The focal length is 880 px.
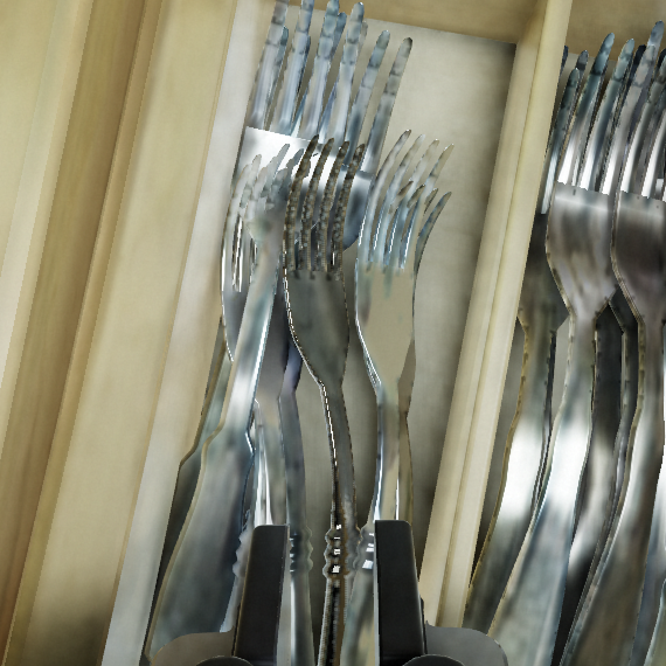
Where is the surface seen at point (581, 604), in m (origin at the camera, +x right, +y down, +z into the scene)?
(0.056, 0.061, 0.199)

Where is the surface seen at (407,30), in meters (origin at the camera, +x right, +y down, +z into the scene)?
(0.020, -0.079, 0.229)

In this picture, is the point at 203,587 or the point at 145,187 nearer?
the point at 145,187

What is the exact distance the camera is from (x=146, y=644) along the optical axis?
19.8 centimetres

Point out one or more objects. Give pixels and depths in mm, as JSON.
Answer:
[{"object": "fork", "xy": [310, 305], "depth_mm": 200}]

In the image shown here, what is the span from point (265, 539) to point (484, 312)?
70 millimetres

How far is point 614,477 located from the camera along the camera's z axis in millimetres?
198

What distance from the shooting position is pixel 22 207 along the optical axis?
171mm

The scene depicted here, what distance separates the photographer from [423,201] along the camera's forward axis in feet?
0.67

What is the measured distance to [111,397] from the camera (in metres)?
0.17

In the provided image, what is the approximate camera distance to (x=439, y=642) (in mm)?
136

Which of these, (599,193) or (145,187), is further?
(599,193)

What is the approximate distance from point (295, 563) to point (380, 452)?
32 millimetres

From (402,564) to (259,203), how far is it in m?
0.09

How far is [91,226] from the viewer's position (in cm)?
19.9

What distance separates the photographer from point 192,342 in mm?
194

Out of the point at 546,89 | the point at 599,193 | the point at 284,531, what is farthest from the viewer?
the point at 599,193

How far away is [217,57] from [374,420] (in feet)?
0.32
